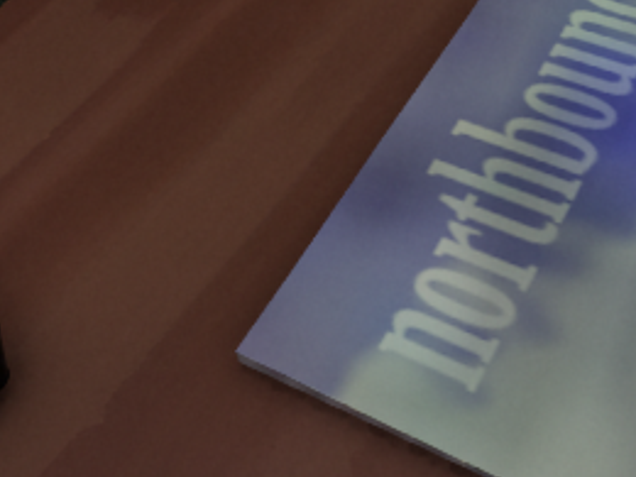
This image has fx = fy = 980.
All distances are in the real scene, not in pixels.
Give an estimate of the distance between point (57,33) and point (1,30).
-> 1.9 centimeters.
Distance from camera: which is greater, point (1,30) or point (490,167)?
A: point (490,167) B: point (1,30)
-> B
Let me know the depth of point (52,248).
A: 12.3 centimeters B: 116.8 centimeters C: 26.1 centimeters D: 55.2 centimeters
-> C
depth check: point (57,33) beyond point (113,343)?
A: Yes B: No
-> A
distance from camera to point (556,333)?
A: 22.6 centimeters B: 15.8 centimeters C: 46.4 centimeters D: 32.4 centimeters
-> A
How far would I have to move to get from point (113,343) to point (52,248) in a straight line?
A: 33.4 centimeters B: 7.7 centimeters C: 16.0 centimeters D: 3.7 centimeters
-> D
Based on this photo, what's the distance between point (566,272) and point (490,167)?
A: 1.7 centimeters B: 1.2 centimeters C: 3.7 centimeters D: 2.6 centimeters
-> C
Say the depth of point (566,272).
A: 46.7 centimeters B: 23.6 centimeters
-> B
